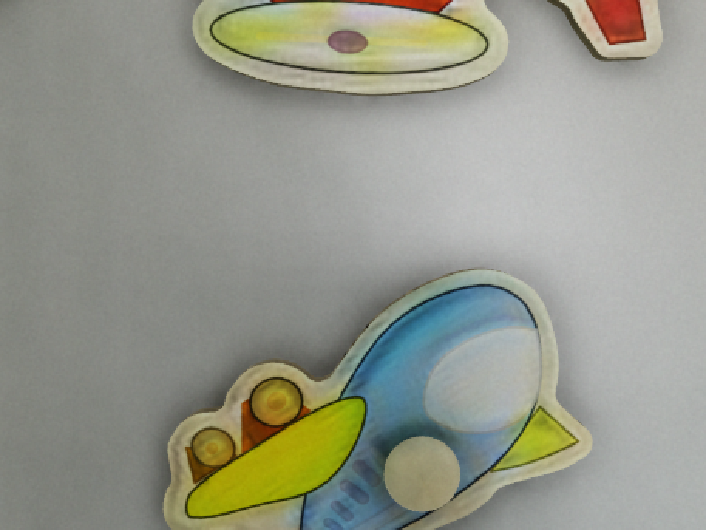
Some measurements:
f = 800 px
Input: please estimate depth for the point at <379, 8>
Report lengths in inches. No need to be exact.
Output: 5 in.
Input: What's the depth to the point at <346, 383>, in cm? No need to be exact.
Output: 14 cm.
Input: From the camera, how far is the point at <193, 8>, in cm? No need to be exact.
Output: 14 cm.
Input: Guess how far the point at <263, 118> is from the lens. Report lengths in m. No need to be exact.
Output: 0.14 m.
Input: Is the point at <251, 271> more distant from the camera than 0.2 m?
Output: No.
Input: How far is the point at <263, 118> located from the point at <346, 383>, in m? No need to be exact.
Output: 0.05 m.
